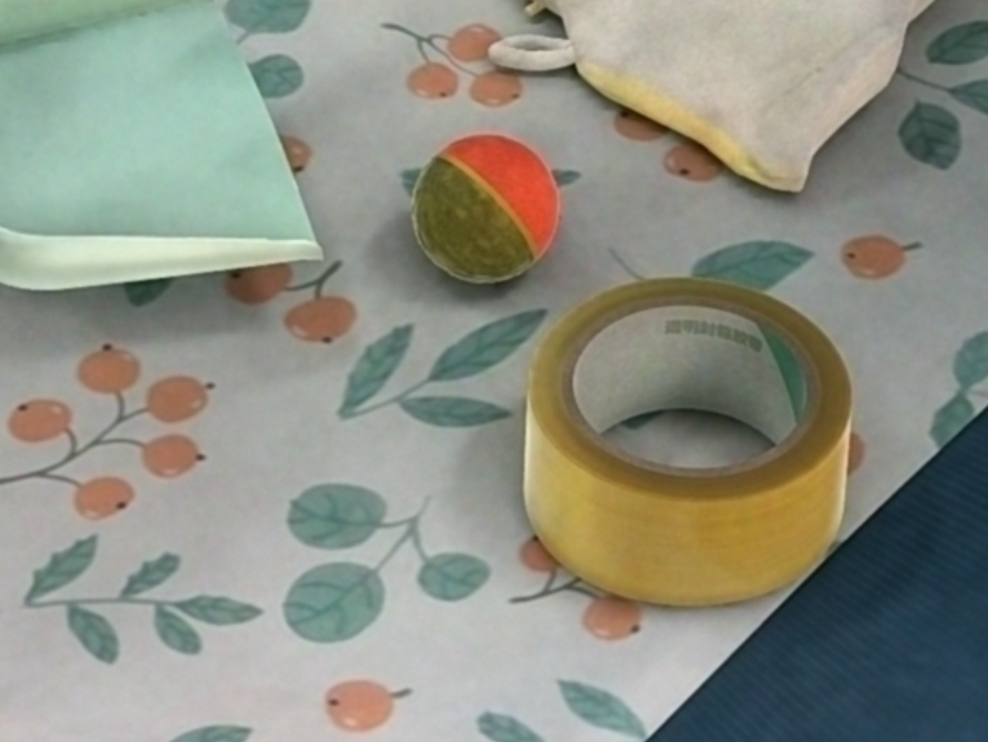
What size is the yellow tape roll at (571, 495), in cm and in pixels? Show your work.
Actual span ≈ 10.0 cm
Opposite edges: (526, 435), (848, 447)
Span in pixels = √((848 - 526)² + (447 - 435)²) = 322 px
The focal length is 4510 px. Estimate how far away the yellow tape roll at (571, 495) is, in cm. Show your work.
Depth = focal length × actual span / span in pixels = 4510 × 10.0 / 322 = 140.1 cm
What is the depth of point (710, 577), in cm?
140.0
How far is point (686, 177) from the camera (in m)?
1.56
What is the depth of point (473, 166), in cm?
148.9
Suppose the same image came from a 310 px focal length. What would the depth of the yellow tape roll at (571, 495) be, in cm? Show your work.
Depth = focal length × actual span / span in pixels = 310 × 10.0 / 322 = 9.6 cm
